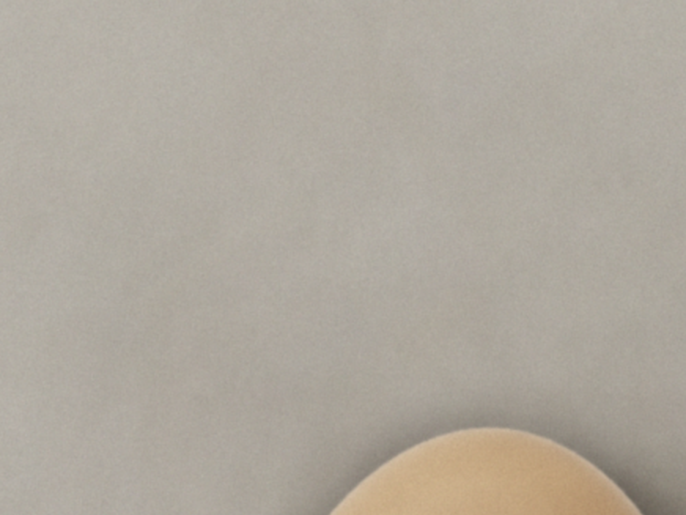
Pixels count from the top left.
Tell me how far into the scene pixel x=266, y=311 sits, measured from the camera. Answer in cm.
about 14.8 cm

In this picture, how far from the camera is pixel x=397, y=71? Answer in cm.
about 15.8 cm

Distance from pixel x=546, y=197 to pixel x=397, y=71? Answer in cm.
about 2.2 cm

From where the camera is, is pixel x=106, y=274 the more distant one compared to pixel x=504, y=474? (Y/N)
Y

